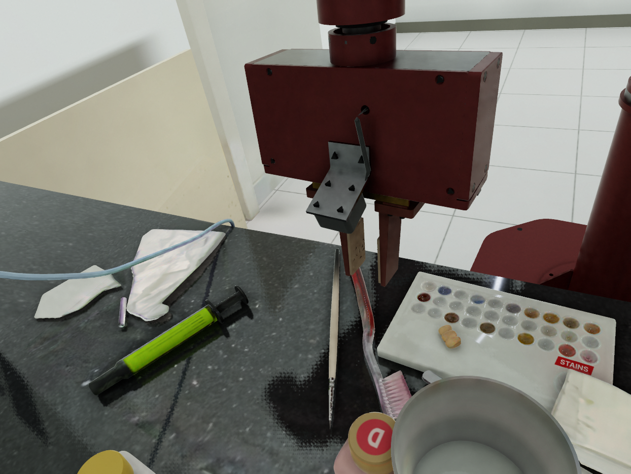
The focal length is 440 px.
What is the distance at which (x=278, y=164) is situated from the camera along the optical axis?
298 mm

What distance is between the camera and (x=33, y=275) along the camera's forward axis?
292 mm

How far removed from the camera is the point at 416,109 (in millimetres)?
226

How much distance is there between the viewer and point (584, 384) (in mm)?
282

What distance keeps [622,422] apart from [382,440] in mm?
155

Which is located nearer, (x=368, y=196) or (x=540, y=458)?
(x=540, y=458)

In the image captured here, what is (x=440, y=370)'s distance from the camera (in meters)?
0.313

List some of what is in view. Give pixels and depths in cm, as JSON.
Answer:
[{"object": "tan dental crown", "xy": [448, 337], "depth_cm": 32.7}, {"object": "light blue cord", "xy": [17, 276], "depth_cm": 28.4}, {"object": "fine brush", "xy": [333, 307], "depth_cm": 37.9}, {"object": "green syringe", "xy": [154, 352], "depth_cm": 36.0}, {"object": "tissue", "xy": [72, 291], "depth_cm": 45.2}]

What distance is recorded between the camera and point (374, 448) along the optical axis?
0.221 m

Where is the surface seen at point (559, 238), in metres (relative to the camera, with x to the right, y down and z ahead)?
(0.636, 0.003, 1.151)

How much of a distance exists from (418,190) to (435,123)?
0.040 meters

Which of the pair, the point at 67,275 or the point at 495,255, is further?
the point at 495,255

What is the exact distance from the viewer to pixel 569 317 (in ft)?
1.090

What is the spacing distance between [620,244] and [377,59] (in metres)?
0.780

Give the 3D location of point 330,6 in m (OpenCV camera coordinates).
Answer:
(0.008, -0.115, 0.221)

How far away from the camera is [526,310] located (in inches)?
13.56

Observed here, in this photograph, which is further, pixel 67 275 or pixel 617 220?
pixel 617 220

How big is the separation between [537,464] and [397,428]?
7.2 centimetres
